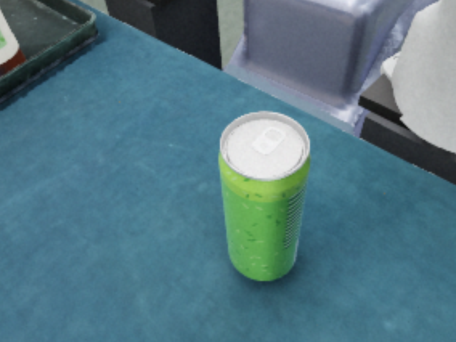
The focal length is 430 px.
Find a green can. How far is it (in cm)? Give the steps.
Pixel: (278, 151)
Endpoints: (223, 196), (305, 196)
Apparent size = 305 - 223 = 82 px
Actual size: about 5.1 cm
Depth = focal length * actual size / apparent size = 430 * 5.1 / 82 = 26.7 cm
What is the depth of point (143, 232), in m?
0.400
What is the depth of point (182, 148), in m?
0.460
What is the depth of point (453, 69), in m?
0.362
